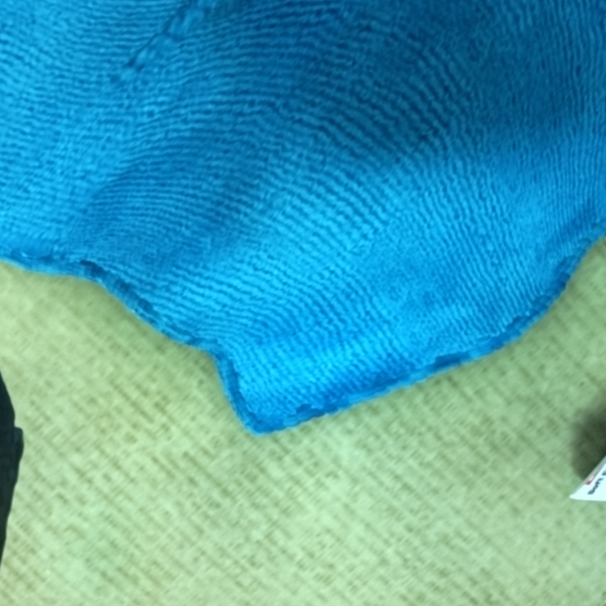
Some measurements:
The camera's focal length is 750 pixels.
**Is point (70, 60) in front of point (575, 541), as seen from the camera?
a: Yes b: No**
a

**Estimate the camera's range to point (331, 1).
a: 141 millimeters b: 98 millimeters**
a

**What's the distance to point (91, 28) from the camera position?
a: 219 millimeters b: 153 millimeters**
b

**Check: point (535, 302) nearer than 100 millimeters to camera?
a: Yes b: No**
b

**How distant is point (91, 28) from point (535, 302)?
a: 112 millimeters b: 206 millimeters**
a

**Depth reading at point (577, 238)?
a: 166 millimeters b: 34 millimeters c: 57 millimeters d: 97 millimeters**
a

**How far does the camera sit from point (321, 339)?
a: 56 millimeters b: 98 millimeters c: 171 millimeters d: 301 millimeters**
c

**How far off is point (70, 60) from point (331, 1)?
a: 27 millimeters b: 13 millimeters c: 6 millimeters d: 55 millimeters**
d

